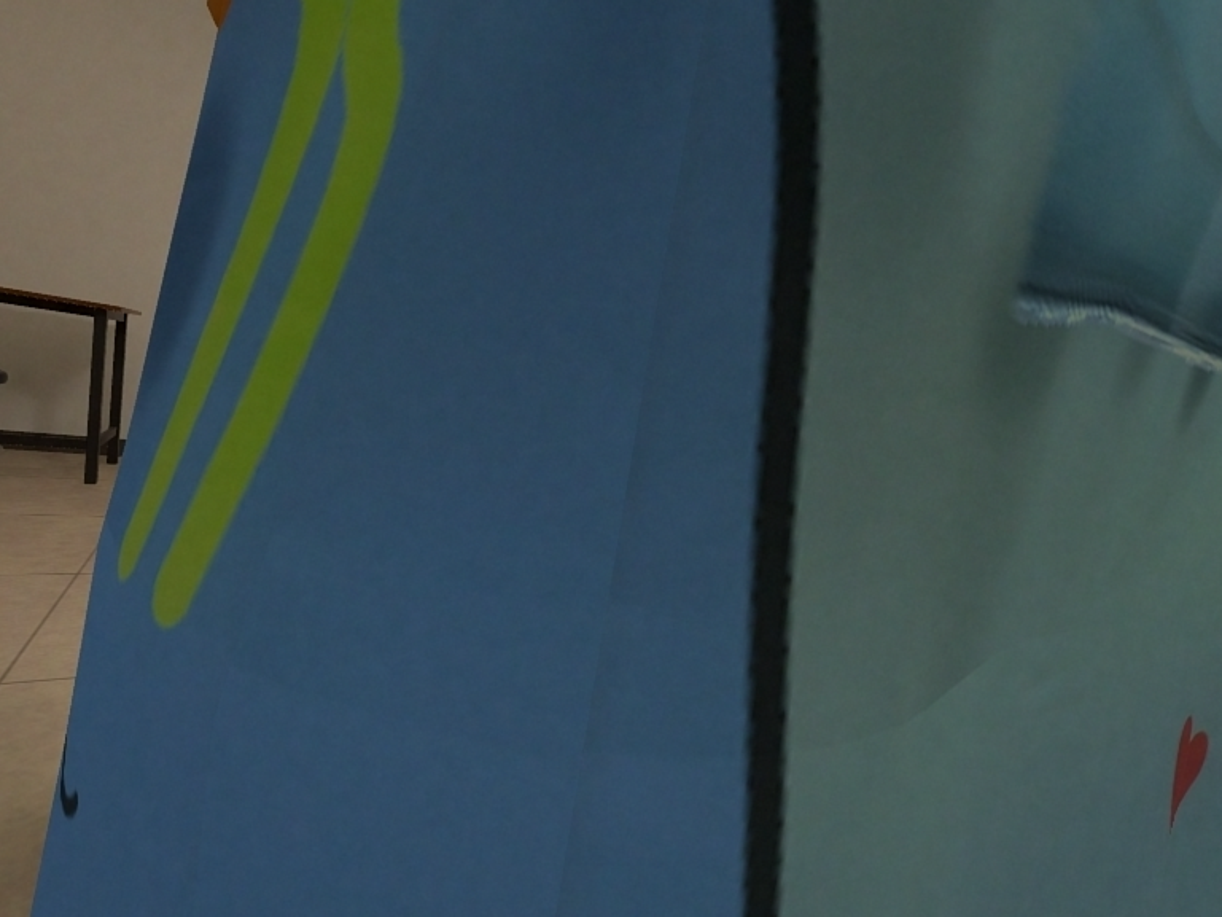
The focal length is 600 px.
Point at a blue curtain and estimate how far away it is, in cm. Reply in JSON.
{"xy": [495, 540], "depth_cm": 7.6}
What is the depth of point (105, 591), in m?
0.116
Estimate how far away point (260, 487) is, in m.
0.091
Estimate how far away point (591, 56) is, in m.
0.084
